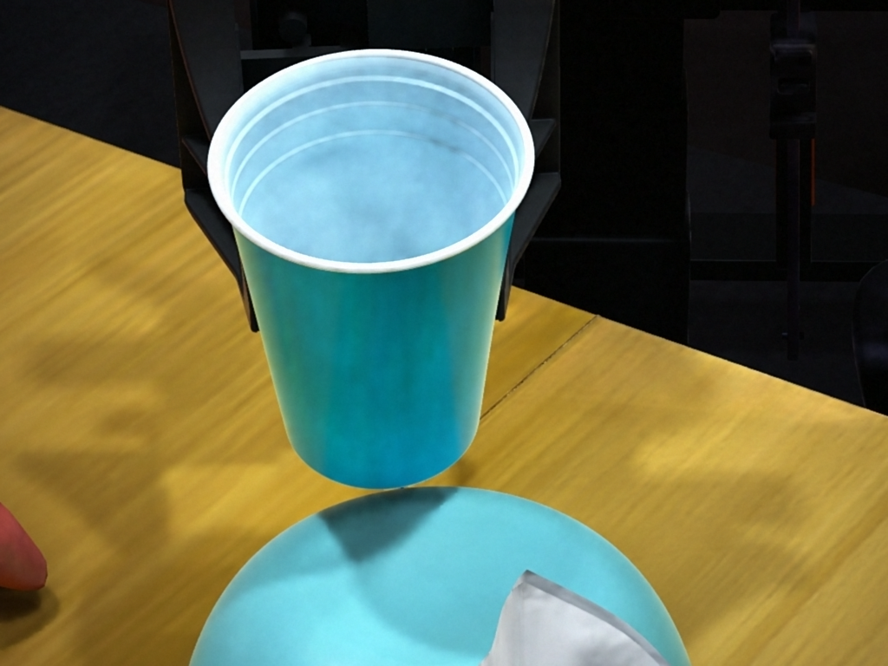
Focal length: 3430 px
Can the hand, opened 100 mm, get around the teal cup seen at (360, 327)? Yep.
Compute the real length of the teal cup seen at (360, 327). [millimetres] 133 mm.
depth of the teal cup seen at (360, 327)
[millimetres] 1008 mm.
